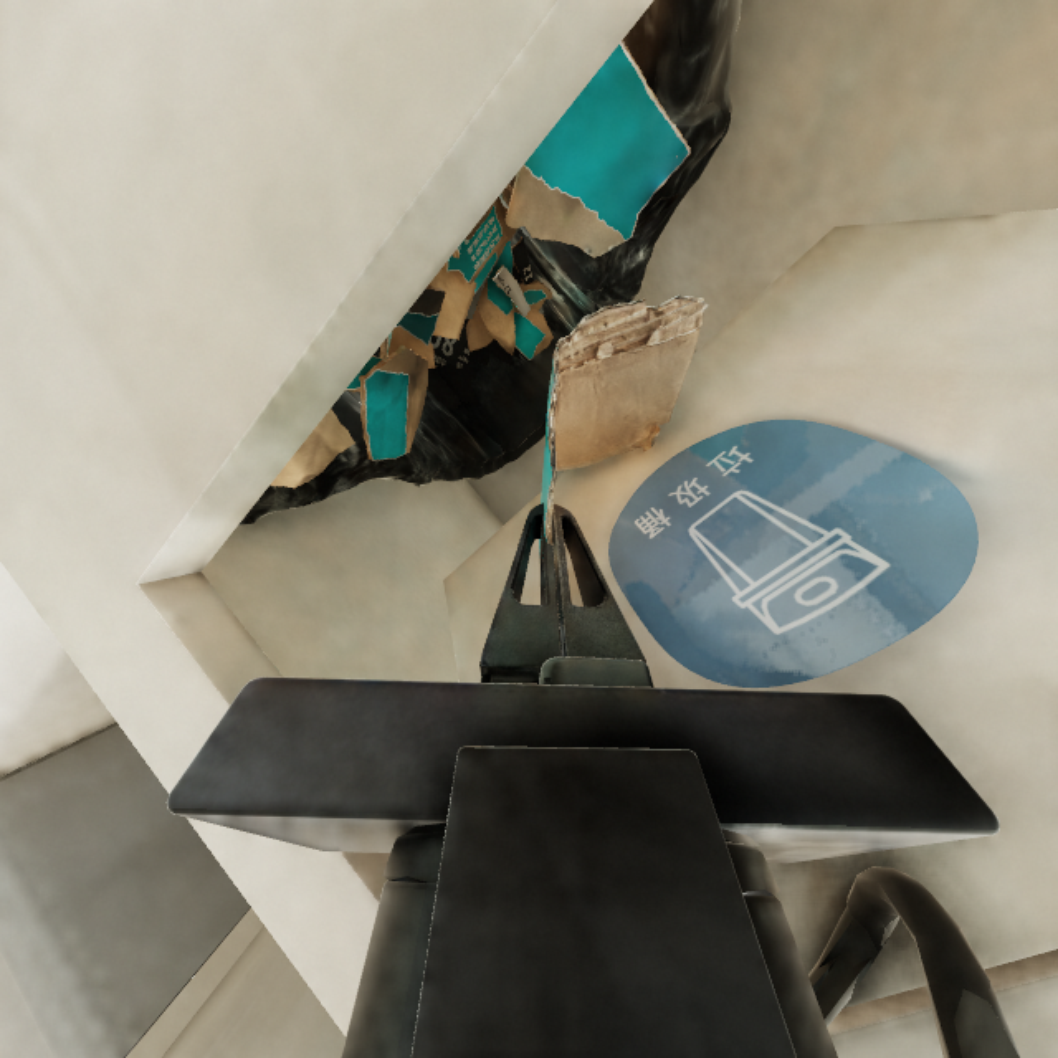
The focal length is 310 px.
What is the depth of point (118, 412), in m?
0.09
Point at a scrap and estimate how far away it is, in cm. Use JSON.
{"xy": [405, 382], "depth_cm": 19.0}
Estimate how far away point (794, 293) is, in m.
0.15
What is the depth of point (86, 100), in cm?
8.3
